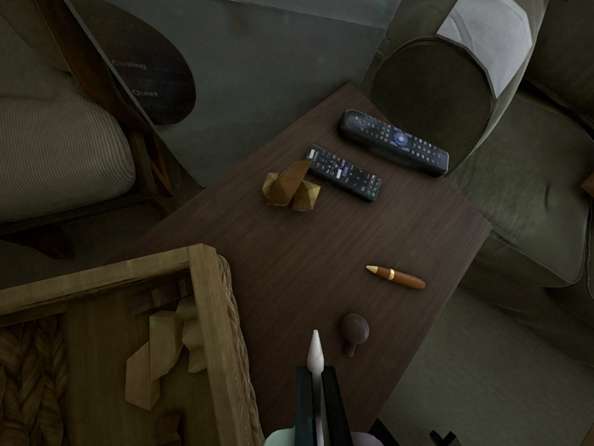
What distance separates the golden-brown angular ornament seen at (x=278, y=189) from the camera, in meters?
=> About 0.236 m from the camera.
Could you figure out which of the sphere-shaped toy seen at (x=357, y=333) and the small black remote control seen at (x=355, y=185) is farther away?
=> The small black remote control is deeper.
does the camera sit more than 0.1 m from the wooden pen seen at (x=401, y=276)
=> Yep
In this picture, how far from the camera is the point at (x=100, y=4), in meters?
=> The point at (x=100, y=4) sits about 0.245 m away.
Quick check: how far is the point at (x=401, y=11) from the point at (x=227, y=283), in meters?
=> I get 1.596 m.
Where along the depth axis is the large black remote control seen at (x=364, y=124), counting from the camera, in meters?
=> Around 0.324 m.
